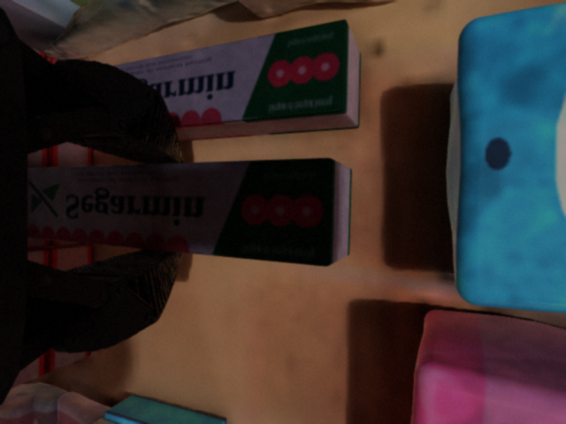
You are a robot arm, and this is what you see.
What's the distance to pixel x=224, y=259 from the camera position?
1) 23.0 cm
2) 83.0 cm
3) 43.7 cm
1
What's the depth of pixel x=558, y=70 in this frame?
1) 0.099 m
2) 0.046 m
1
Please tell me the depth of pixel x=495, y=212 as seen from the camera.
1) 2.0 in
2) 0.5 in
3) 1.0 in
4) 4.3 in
4
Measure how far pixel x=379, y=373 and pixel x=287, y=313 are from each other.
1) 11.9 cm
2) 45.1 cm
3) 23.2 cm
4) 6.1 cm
4
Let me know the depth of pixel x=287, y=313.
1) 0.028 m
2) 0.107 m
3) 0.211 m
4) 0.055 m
3
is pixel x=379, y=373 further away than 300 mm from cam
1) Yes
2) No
2
